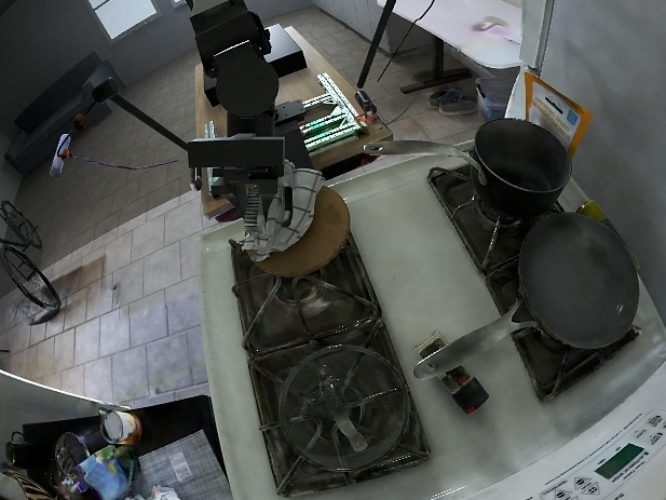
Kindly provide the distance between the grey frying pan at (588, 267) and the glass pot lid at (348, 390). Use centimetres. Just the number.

40.0

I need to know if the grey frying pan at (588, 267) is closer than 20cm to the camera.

no

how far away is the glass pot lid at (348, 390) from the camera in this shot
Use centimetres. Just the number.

36.4

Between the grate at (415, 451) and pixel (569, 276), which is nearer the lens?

grate at (415, 451)

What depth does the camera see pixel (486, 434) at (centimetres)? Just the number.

34.5

